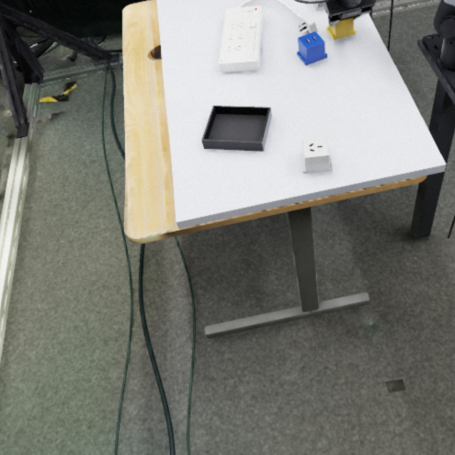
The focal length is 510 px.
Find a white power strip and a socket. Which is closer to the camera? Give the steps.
White power strip: at (240, 43), depth ≈ 116.2 cm
Socket: at (321, 158), depth ≈ 90.6 cm
Compare the depths: 90.6 < 116.2
Closer: socket
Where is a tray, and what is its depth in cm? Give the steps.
Location: (233, 134)
Opposite edges: (206, 126), (268, 129)
Size in the image = √((268 - 206)² + (129 - 126)²) = 62 px
True size ≈ 12.4 cm
Depth = focal length × true size / size in the image = 510 × 12.4 / 62 = 102.0 cm
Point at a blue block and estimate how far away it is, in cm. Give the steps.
Location: (314, 42)
Opposite edges: (306, 34), (316, 61)
Size in the image = √((316 - 306)² + (61 - 34)²) = 29 px
True size ≈ 6.1 cm
Depth = focal length × true size / size in the image = 510 × 6.1 / 29 = 107.3 cm
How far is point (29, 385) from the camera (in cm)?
139.6
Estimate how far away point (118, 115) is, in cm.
203.7
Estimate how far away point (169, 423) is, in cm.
127.9
